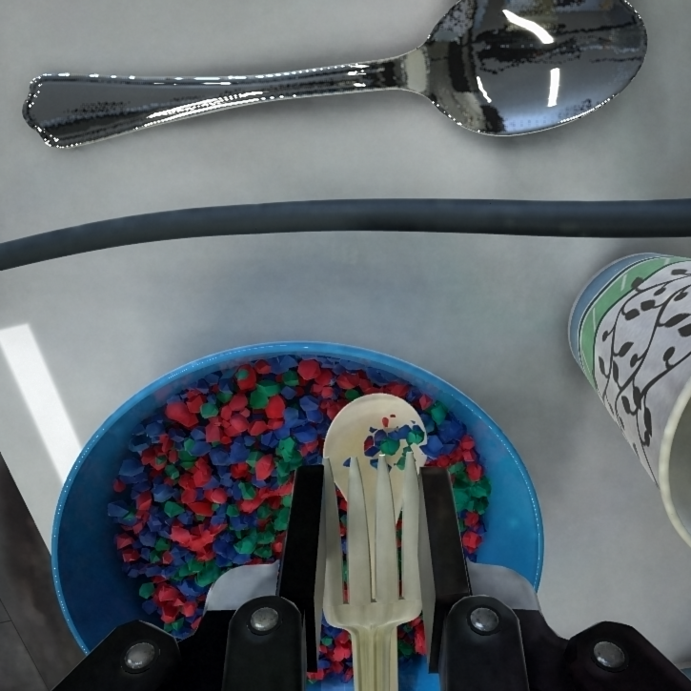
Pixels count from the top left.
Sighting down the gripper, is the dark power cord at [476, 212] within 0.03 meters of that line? Nope.
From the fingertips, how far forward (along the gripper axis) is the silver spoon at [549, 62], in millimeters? Around 141 millimeters to go.
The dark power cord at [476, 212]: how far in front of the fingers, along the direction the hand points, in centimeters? Approx. 4.0 centimeters.
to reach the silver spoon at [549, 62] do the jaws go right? Yep.
